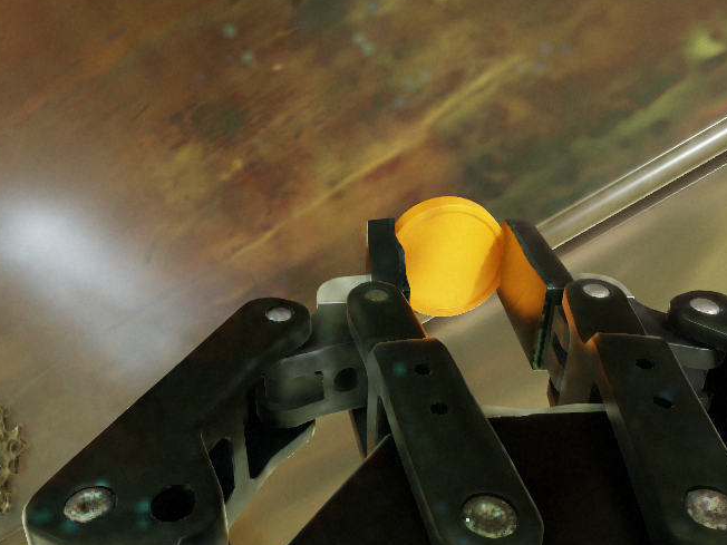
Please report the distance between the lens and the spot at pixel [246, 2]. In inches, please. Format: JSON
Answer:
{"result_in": 11.7}
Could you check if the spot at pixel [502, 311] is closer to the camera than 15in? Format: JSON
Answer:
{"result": true}
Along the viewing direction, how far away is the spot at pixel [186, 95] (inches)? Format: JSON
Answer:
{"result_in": 11.7}
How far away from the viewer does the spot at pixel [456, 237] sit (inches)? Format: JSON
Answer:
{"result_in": 6.5}
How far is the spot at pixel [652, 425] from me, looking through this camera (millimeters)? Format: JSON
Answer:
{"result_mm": 87}
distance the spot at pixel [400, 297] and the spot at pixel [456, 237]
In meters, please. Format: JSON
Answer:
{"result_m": 0.047}
